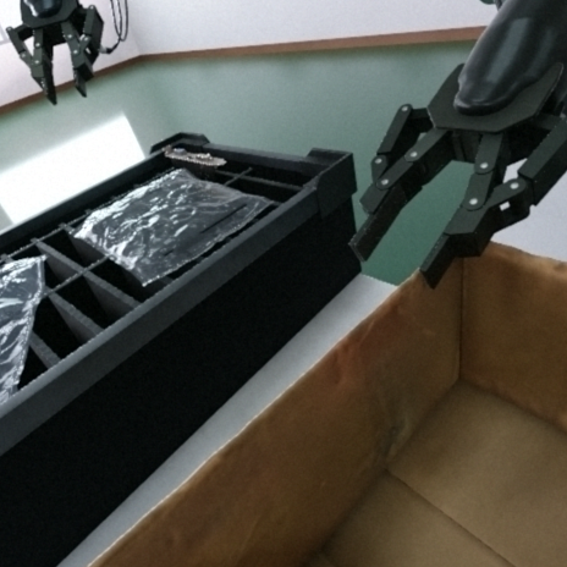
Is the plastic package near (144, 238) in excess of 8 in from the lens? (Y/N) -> Y
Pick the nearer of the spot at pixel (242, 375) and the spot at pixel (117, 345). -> It's the spot at pixel (117, 345).
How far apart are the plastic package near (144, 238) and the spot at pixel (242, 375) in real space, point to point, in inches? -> Best guess: 6.7 in.
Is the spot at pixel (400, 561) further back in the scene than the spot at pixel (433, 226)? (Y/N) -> N
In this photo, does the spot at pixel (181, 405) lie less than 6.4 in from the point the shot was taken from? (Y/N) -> N
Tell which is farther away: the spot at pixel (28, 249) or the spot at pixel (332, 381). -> The spot at pixel (28, 249) is farther.
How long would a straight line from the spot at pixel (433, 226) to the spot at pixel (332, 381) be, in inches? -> 69.5 in or so.
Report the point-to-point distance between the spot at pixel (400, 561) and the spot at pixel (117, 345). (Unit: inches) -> Just about 9.8 in.
